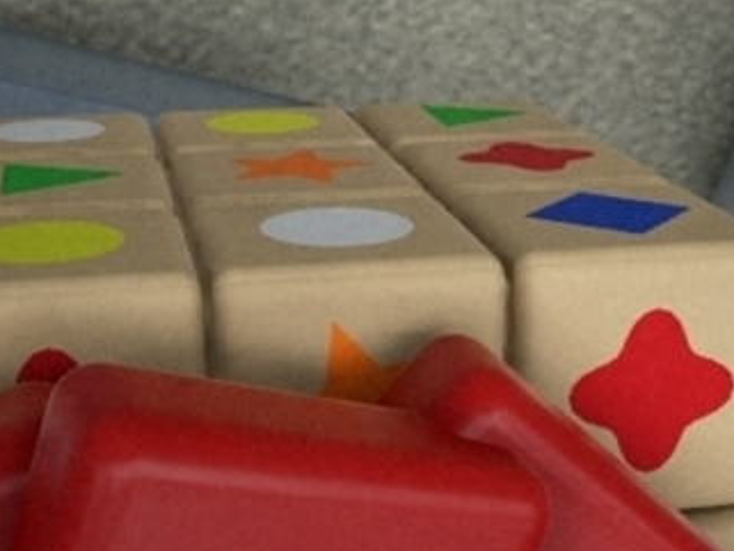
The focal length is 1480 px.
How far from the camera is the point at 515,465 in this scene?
7.5 centimetres

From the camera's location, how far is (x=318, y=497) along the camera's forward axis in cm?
6.8

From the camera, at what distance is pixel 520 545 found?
74mm

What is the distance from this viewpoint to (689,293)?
88 millimetres

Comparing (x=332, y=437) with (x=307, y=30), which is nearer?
(x=332, y=437)

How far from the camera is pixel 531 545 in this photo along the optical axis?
74mm

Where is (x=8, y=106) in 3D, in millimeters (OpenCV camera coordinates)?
(-54, -25, 222)

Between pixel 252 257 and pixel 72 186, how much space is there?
0.075ft

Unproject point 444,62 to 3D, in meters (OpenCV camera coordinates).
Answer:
(0.017, -0.045, 0.317)

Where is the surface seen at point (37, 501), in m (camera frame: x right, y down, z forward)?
(-0.015, 0.011, 0.069)

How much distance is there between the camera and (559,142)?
11.8cm

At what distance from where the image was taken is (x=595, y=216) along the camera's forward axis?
95 mm

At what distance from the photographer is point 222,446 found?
6.7 centimetres

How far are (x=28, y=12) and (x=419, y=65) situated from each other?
81 millimetres

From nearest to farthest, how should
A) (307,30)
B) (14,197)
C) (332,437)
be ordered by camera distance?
(332,437)
(14,197)
(307,30)

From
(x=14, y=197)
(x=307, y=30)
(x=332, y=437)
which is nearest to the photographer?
(x=332, y=437)

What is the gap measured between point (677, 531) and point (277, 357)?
2.5cm

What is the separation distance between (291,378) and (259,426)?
0.016 metres

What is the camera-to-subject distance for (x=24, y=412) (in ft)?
0.247

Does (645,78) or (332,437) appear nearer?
(332,437)

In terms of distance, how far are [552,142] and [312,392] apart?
4.1 centimetres
